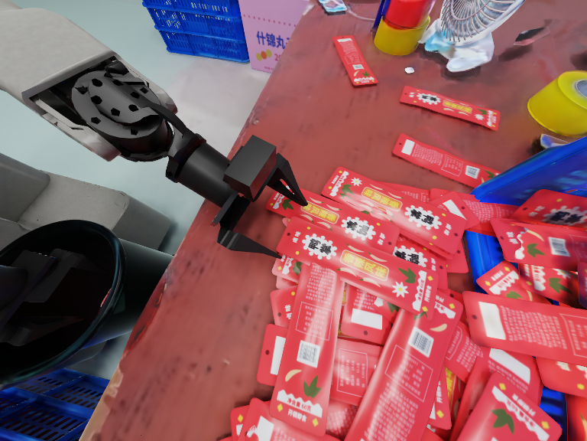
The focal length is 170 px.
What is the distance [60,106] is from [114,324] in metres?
0.360

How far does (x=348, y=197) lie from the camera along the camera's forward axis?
1.036 ft

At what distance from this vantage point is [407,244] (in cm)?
28.6

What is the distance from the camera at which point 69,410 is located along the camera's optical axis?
0.447 meters

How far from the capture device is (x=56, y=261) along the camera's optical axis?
0.879 ft

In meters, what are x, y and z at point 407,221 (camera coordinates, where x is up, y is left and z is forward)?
(-0.002, -0.191, 0.287)

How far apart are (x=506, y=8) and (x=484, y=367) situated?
0.678 meters

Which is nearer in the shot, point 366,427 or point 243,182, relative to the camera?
point 243,182

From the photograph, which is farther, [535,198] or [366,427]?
[535,198]

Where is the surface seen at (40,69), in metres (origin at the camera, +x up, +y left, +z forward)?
(0.131, 0.220, 0.148)

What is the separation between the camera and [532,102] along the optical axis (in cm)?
42.8

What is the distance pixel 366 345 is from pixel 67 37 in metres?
0.470

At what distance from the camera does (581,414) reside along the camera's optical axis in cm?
20.5

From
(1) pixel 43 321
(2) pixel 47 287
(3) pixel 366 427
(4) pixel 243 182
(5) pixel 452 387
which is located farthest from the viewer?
(1) pixel 43 321

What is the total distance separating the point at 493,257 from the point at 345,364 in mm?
298

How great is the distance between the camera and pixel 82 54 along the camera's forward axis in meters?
0.160

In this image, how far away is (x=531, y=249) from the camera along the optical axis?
10.26 inches
